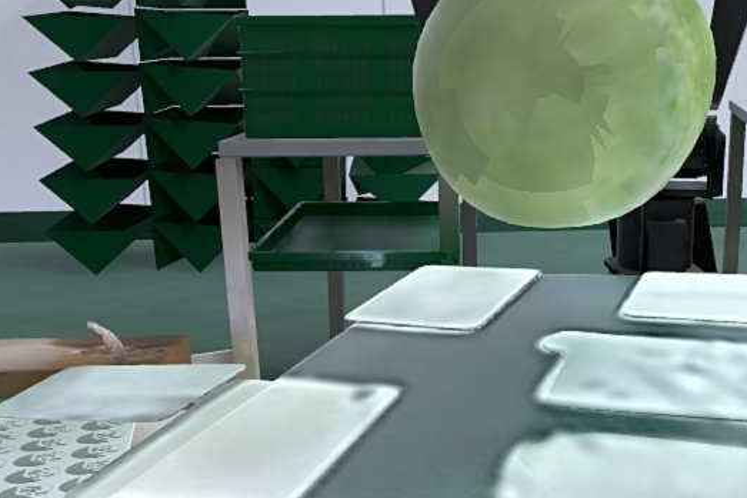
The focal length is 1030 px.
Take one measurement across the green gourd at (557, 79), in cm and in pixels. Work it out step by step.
True size: about 6.3 cm
Endpoints: (412, 79), (715, 79)
Size in the image = 715 - 412 = 303 px
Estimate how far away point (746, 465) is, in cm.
22.0
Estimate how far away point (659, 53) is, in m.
0.197
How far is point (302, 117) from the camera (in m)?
1.912
